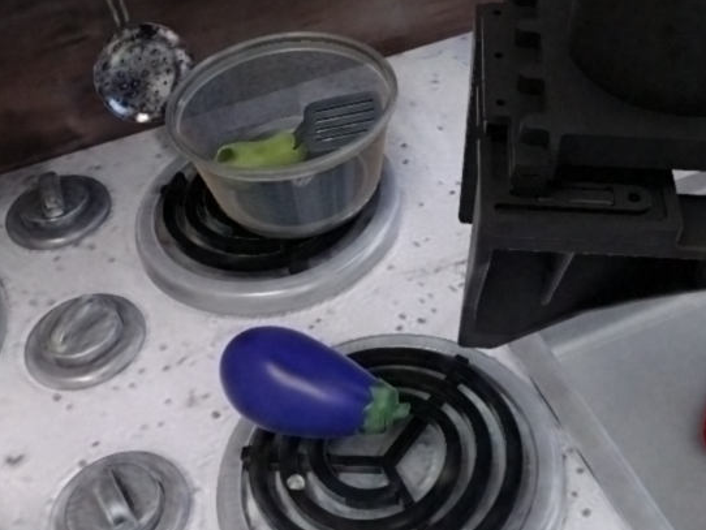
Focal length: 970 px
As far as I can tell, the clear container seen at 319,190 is 42.6 cm from the camera.
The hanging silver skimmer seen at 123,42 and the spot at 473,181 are 20.8 cm apart.
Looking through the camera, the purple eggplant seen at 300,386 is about 35.4 cm away.
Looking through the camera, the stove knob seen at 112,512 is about 36.7 cm away.
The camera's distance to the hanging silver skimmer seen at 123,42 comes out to 45.9 cm.
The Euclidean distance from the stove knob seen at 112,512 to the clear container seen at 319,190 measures 15.6 cm.
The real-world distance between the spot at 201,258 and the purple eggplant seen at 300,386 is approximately 12.6 cm.
